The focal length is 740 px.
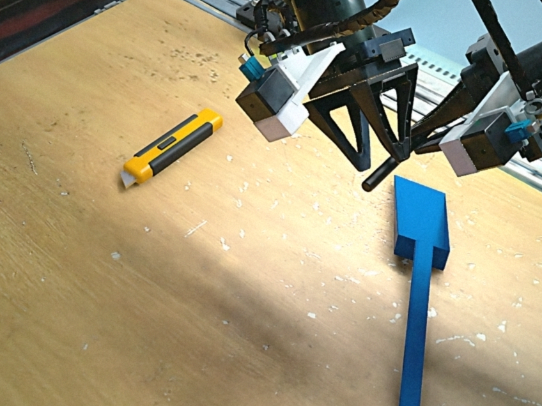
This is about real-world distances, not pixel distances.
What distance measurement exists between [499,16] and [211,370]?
2.332 ft

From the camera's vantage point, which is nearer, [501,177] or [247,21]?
[501,177]

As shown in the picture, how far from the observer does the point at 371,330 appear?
70.2cm

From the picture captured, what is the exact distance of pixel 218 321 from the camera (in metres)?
0.703

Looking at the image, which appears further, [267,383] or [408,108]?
[267,383]

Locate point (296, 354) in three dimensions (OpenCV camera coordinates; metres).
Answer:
(0.023, 0.140, 0.681)

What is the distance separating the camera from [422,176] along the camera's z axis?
2.787ft

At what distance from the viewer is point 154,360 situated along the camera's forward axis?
2.201ft

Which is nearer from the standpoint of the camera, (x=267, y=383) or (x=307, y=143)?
(x=267, y=383)

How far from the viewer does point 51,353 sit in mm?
671

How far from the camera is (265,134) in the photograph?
0.574m

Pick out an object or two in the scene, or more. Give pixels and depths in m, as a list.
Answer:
- box cutter [155,152]: 0.836 m
- black pen [383,169]: 0.618 m
- blue dustpan [420,226]: 0.786 m

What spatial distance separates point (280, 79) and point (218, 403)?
0.287 meters

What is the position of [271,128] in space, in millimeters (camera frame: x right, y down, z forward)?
(1, -57, 564)

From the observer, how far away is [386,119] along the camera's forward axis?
1.943 ft

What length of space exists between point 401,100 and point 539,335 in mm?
275

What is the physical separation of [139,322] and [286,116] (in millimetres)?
267

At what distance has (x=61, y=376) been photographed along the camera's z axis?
2.153 ft
